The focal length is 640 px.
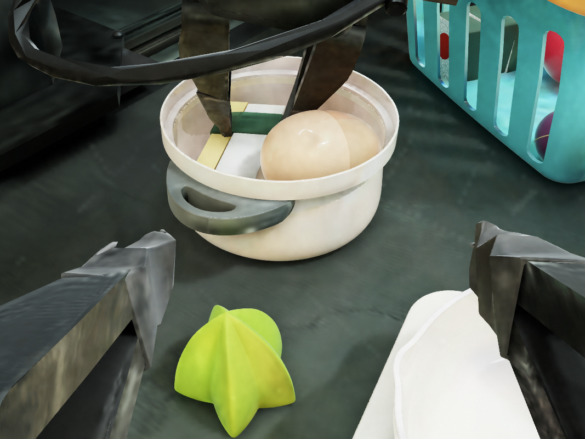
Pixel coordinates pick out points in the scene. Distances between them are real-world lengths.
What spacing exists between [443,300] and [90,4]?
432mm

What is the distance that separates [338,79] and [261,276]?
0.097 m

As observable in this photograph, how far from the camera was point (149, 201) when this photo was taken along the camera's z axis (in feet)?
1.132

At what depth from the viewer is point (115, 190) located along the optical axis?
0.351 metres

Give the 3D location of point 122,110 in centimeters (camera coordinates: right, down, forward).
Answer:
(-11.0, -7.1, 41.2)

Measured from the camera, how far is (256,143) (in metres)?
0.320

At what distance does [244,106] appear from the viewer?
1.153ft

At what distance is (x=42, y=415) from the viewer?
0.086m

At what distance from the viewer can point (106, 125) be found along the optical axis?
398 mm

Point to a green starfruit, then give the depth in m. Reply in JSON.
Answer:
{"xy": [211, 361], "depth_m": 0.237}

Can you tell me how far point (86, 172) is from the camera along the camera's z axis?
14.27 inches

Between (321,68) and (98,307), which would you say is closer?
(98,307)

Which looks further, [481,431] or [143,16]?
[143,16]

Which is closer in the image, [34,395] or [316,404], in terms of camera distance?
[34,395]

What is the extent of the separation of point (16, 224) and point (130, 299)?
0.234 meters

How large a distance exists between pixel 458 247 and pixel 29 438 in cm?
26.9

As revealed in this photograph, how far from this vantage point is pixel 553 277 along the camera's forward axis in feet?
0.368

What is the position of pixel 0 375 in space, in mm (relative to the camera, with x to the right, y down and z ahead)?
(-37, 20, 80)
